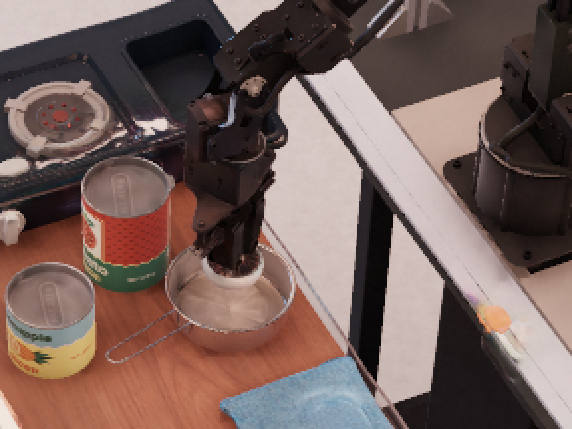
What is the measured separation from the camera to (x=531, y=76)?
1891 mm

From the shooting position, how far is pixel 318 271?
295.0cm

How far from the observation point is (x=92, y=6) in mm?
3267

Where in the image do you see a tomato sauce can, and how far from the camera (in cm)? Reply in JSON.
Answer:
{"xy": [128, 265], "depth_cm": 190.4}

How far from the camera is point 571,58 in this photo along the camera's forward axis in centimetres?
185.7

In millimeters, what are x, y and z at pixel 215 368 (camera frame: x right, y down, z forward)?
(-52, 113, 1876)

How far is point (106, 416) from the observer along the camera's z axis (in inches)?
72.40

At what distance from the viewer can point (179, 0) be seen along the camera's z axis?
2.101m

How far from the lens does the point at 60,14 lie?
325.3cm

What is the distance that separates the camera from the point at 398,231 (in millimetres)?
3001

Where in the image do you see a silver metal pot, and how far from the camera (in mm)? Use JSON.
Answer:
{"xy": [185, 286], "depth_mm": 1931}

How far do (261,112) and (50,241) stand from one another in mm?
291

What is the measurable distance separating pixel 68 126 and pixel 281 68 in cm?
30.4

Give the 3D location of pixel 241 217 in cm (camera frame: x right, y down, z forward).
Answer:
(-3.2, 0.2, 181.3)

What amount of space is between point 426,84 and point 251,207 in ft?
1.122
